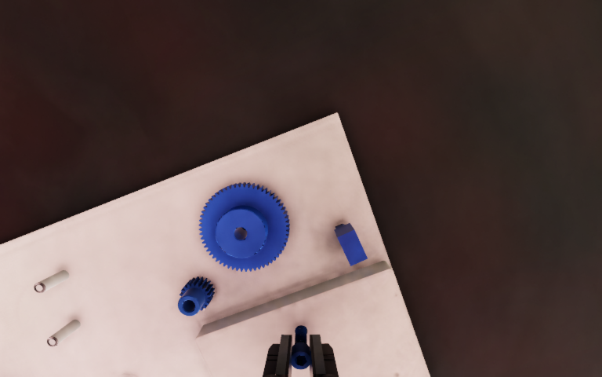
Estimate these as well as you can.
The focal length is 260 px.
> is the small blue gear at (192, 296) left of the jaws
yes
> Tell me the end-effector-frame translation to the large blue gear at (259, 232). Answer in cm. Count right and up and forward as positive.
(-2.7, +7.5, +1.0)
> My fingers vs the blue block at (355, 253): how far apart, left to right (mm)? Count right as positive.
+34
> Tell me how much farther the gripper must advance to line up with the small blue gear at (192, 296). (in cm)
1.5
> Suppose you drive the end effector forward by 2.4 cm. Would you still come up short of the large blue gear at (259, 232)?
no
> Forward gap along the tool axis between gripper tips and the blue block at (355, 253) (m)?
0.005
